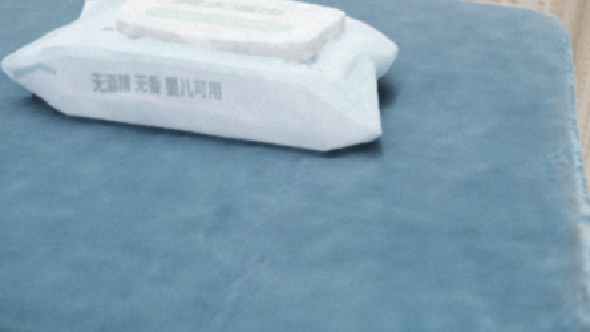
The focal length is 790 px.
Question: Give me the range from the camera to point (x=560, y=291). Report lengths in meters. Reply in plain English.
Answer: Maybe 0.30 meters.

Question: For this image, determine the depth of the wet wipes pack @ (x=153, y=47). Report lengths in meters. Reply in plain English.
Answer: 0.41 meters.

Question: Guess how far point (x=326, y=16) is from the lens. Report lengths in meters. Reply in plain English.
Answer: Roughly 0.44 meters from the viewpoint.

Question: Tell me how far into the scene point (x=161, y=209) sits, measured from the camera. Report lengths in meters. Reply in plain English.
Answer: 0.35 meters or so.

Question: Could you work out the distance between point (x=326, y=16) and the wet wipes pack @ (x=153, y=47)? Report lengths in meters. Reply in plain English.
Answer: Roughly 0.10 meters.

